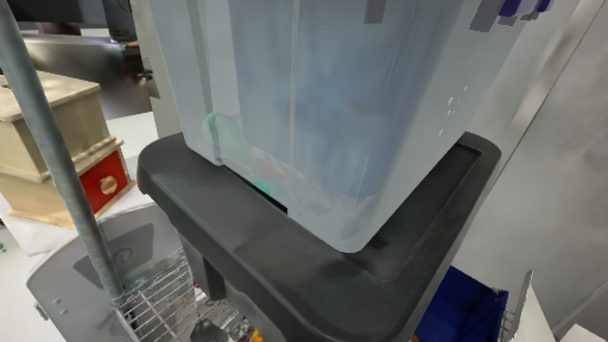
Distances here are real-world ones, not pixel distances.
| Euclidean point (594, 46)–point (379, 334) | 103.6 cm |
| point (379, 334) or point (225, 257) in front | Point (379, 334) |
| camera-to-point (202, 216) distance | 32.0 cm |
